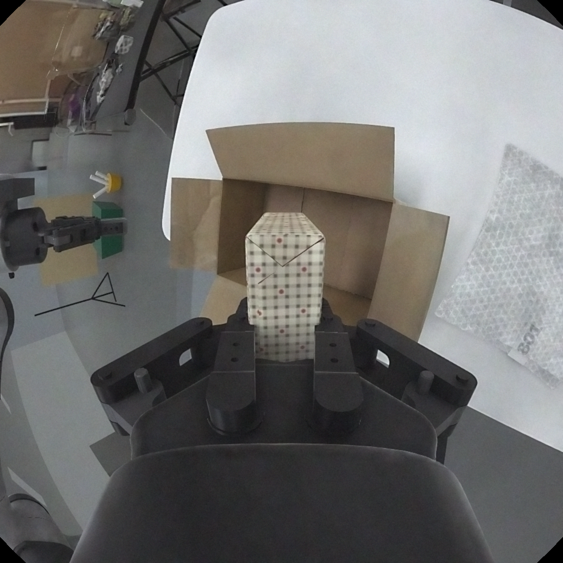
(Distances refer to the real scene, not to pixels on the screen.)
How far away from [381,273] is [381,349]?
0.157m

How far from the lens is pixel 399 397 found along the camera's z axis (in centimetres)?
8.8

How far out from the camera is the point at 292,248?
0.098 metres

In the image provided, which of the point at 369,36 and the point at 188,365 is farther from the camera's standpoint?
the point at 369,36

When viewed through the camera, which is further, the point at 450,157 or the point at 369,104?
the point at 369,104

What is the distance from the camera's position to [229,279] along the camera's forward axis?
14.24 inches

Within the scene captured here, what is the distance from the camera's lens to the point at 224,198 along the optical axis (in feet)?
1.109

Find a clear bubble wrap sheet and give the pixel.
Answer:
[479, 333]

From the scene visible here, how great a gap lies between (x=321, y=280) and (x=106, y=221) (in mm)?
314

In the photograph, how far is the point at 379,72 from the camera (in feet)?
0.855

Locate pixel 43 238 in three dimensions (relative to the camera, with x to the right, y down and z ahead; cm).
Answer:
(-28.3, -5.1, 21.8)

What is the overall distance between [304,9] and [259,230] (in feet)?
1.569

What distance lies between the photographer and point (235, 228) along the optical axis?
376 millimetres

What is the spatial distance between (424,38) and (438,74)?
0.065m

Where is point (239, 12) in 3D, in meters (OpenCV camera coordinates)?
(-0.086, -0.558, 0.332)

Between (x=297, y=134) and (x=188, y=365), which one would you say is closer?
(x=188, y=365)

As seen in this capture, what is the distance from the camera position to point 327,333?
92 mm

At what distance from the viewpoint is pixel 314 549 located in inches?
0.55
